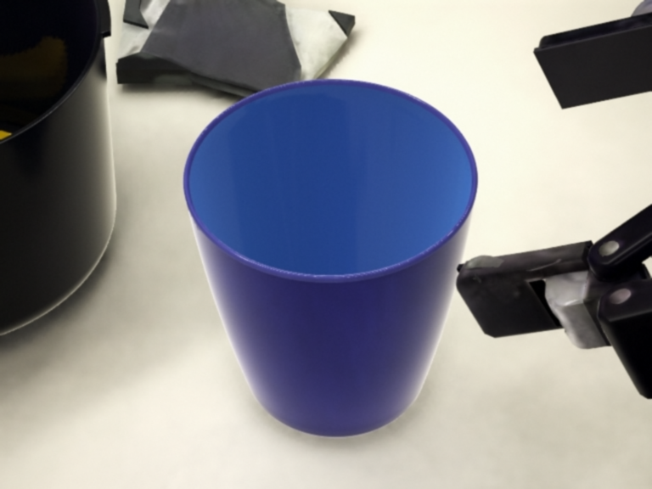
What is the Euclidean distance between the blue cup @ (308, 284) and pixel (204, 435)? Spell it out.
Three inches

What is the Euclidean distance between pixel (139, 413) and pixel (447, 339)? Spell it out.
Four inches

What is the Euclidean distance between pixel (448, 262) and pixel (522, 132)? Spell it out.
Six inches

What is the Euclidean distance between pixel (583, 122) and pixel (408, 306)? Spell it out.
Seven inches

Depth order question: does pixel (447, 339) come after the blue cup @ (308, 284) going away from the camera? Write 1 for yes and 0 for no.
1

